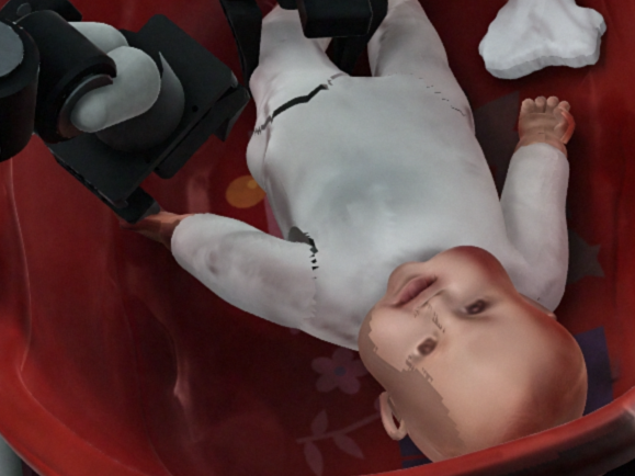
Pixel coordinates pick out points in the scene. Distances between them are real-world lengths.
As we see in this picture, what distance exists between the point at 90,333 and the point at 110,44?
0.883ft

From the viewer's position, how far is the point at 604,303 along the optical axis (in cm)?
194.9

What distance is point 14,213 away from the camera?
6.073 feet

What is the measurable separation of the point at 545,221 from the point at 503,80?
163 millimetres

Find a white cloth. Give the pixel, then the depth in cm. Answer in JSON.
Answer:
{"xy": [543, 17], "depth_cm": 207.6}

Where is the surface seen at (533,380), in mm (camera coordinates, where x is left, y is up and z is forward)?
(-126, -83, 1794)

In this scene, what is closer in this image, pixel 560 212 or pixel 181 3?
pixel 560 212

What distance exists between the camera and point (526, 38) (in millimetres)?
2070

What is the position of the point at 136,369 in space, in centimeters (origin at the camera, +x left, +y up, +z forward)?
(11.4, -8.3, 194.1)

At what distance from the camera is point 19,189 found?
187.9 centimetres

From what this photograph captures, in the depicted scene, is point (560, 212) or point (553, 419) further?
point (560, 212)

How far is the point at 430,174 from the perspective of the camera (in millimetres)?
1920

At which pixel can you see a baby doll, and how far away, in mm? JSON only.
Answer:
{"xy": [354, 244], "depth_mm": 1873}

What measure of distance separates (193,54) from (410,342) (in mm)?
216

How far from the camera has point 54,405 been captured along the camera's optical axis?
179.6cm

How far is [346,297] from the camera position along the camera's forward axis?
6.082 ft

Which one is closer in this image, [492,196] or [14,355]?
[14,355]

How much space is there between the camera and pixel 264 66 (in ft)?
6.547

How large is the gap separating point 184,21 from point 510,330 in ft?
1.522
